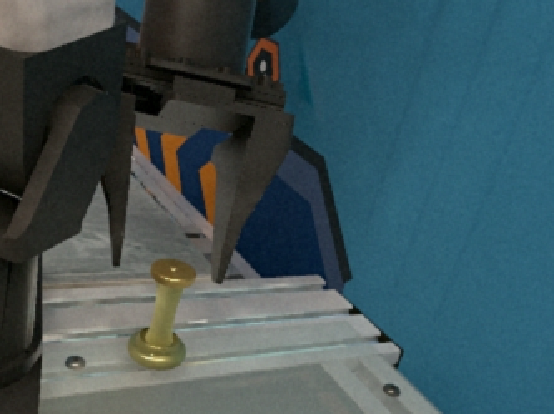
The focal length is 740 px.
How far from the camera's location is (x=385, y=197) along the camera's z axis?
17.71 inches

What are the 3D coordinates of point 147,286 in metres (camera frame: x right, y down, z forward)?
(-0.076, 0.047, 0.427)

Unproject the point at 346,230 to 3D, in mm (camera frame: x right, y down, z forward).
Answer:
(44, 16, 478)

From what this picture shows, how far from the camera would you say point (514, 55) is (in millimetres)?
378

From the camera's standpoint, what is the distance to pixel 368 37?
18.28 inches

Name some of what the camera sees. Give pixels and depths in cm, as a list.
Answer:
- small brass knob (160, 351): 34.7 cm

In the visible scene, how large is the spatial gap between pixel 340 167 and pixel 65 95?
24.7 centimetres

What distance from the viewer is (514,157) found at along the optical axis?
37.5 centimetres

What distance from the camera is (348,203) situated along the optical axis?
47.7cm

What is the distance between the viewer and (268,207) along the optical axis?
0.551 metres

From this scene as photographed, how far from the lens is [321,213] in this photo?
499mm

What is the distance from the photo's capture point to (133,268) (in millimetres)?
436
